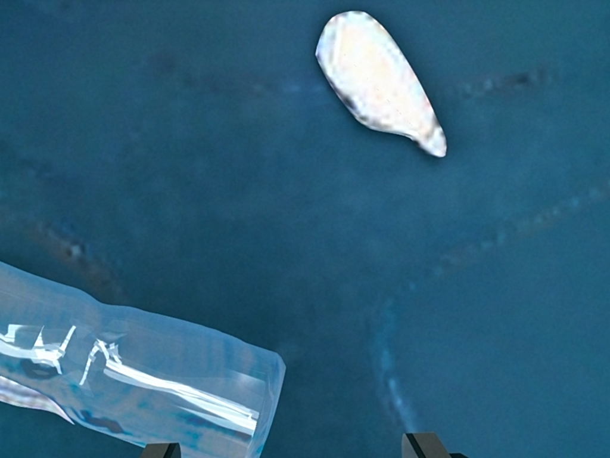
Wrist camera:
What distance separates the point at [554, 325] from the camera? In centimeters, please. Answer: 33.4
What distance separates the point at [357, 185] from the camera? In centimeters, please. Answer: 32.4
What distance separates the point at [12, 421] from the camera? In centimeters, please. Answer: 32.1
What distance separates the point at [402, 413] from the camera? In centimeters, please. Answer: 33.2
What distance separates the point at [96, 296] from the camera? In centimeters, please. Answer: 32.0
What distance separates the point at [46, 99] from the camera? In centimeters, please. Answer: 31.3
